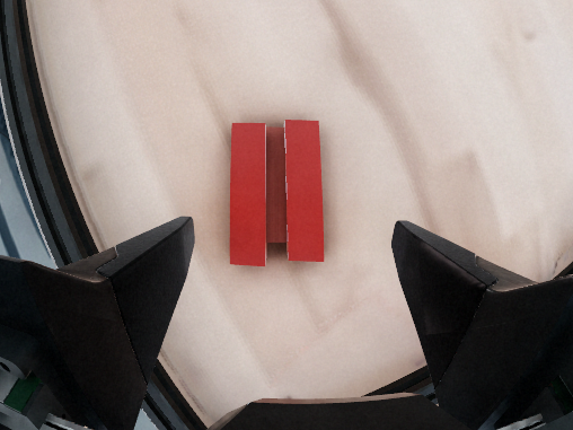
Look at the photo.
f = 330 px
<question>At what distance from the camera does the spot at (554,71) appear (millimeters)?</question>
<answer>about 162mm</answer>
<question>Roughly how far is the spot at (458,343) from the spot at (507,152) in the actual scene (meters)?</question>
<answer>about 0.153m</answer>
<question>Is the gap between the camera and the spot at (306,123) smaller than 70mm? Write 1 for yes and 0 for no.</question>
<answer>0</answer>
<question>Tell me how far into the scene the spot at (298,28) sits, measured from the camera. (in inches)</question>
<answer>about 6.1in</answer>
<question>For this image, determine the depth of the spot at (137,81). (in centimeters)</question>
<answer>about 15.5cm</answer>
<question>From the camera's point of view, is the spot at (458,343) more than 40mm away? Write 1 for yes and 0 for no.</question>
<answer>1</answer>
